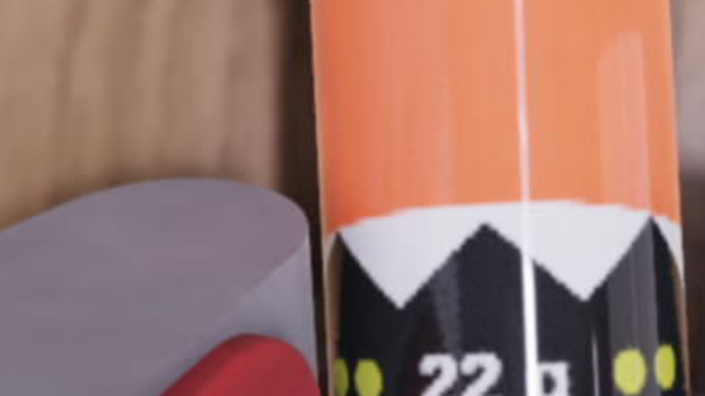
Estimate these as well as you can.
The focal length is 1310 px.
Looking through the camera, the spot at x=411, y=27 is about 3.4 in away.
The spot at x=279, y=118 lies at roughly 5.0 in from the camera.
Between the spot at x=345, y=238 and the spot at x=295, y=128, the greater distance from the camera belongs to the spot at x=295, y=128.
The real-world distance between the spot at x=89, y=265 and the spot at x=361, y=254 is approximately 0.7 in.
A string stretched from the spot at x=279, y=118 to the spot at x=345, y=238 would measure 1.5 in.
